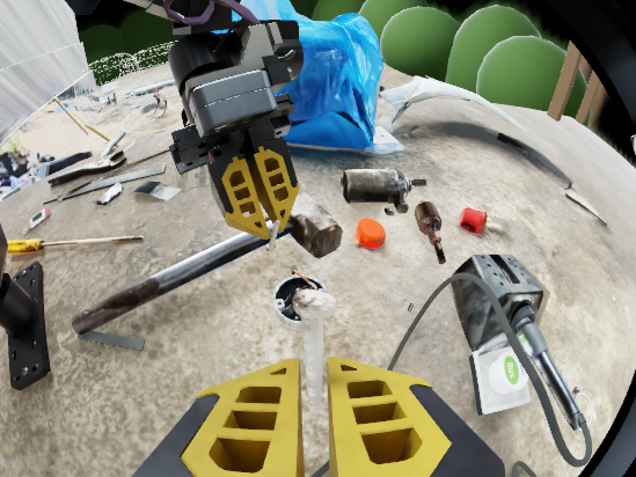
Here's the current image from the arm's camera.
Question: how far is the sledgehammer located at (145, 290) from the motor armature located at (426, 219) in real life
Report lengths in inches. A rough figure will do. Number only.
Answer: 14

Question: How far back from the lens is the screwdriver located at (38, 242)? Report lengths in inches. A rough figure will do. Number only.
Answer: 11

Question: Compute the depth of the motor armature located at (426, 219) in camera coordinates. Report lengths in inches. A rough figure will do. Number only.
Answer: 14

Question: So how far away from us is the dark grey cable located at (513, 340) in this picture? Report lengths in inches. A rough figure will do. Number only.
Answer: 5

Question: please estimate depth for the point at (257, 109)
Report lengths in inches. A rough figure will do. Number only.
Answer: 5

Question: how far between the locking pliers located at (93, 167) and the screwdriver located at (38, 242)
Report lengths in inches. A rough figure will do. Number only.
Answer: 9

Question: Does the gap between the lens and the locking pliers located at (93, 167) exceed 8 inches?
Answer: Yep.

